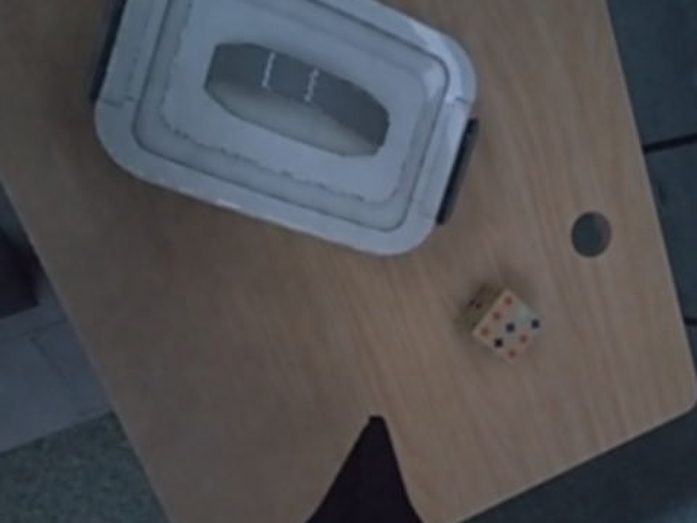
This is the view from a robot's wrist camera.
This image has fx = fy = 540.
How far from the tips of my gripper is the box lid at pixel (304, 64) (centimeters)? 28.7 centimeters.
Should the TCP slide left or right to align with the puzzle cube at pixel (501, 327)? Right.
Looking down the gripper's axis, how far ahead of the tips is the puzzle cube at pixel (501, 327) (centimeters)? 33.4 centimeters.
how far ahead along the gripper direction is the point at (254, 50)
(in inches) 11.2 inches.
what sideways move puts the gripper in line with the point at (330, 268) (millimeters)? Left by 68 millimeters.
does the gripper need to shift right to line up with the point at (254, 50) No.
